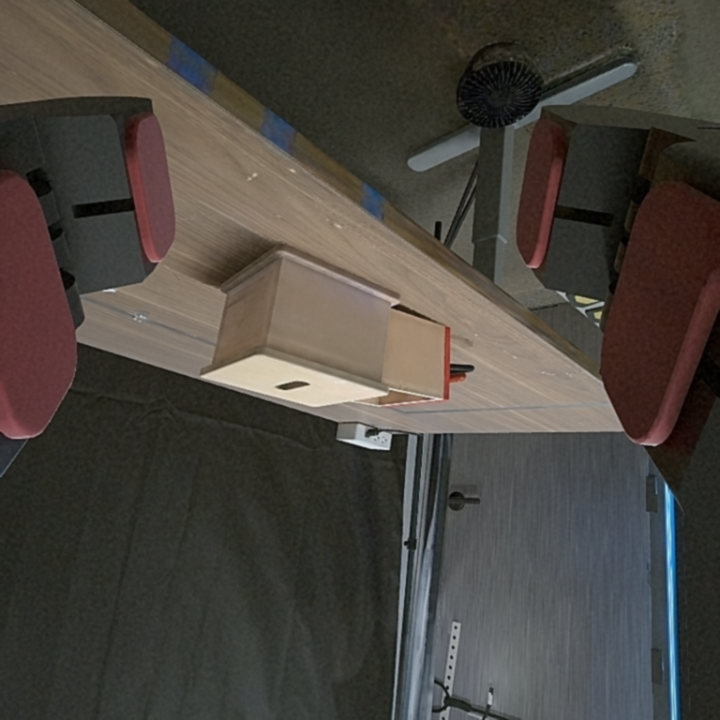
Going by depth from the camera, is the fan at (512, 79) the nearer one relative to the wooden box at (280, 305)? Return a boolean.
false
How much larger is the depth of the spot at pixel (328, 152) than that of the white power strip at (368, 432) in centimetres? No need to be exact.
36cm
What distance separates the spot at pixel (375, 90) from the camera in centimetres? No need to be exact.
146cm
